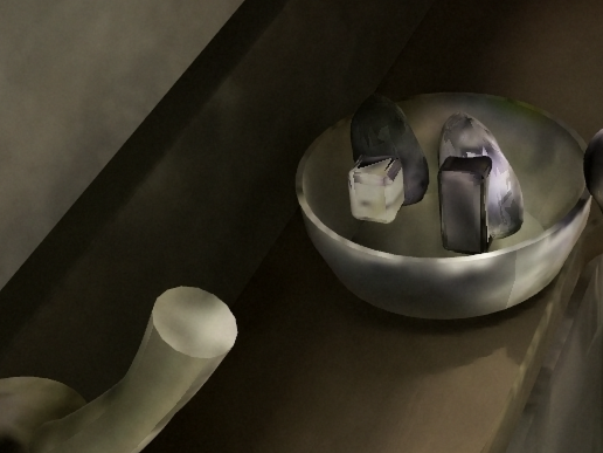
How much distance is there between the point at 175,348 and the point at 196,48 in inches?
14.30

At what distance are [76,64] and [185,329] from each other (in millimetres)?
272

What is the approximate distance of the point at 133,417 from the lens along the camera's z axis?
35.8 cm

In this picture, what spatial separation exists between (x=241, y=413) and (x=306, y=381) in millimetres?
31

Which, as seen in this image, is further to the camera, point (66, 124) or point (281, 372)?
point (281, 372)

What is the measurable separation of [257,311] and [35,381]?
0.30 m

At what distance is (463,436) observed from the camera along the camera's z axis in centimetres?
63.2

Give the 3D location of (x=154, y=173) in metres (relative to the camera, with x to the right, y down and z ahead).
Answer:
(-0.056, -0.020, 0.622)

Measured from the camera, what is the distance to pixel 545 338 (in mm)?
688

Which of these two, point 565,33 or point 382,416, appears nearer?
point 382,416

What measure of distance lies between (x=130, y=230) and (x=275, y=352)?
10.5 cm

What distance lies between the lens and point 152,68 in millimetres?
650

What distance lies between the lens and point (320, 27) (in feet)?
2.49

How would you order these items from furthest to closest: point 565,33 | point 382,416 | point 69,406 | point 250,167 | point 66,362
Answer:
point 565,33 → point 250,167 → point 382,416 → point 66,362 → point 69,406

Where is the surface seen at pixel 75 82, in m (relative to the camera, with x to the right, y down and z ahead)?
(-0.083, -0.053, 0.594)

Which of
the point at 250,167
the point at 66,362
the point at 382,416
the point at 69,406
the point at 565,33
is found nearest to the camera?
the point at 69,406

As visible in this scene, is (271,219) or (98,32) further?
(271,219)

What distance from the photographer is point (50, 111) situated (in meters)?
0.58

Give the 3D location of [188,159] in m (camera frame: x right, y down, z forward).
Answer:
(-0.045, -0.027, 0.648)

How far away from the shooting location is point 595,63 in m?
0.84

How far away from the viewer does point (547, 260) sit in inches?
25.80

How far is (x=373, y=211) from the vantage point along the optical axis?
69.3 centimetres

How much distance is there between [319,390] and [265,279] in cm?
8.0
